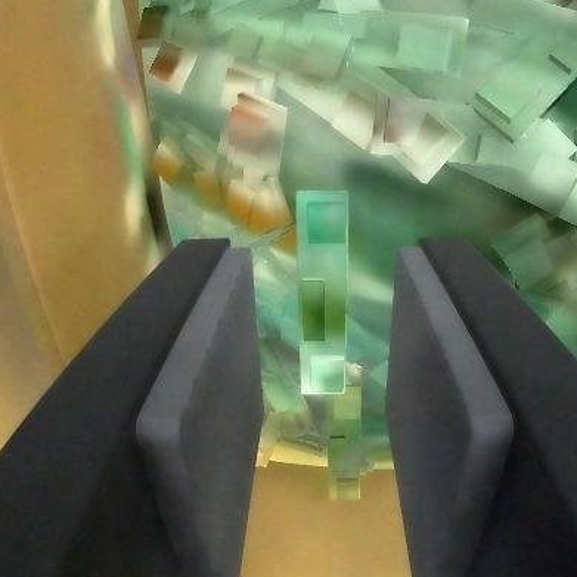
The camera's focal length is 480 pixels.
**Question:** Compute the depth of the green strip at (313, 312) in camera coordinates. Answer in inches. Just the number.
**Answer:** 3.3

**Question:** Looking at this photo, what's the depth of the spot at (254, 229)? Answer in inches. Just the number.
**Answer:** 3.5

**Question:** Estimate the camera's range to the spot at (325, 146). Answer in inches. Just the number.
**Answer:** 3.1

